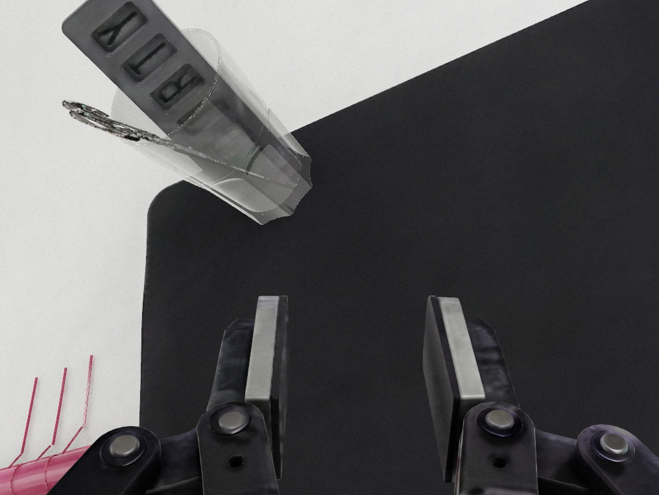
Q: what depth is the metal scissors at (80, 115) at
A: Around 0.401 meters.
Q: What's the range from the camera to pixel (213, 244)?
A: Around 0.531 meters.
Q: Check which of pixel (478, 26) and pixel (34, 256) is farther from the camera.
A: Pixel (34, 256).
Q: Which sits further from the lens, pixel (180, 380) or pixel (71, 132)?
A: Pixel (71, 132).
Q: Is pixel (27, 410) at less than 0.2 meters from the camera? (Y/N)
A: N.
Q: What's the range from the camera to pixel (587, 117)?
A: Around 0.429 meters.
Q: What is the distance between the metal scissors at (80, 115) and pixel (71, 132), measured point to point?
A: Around 0.294 meters.
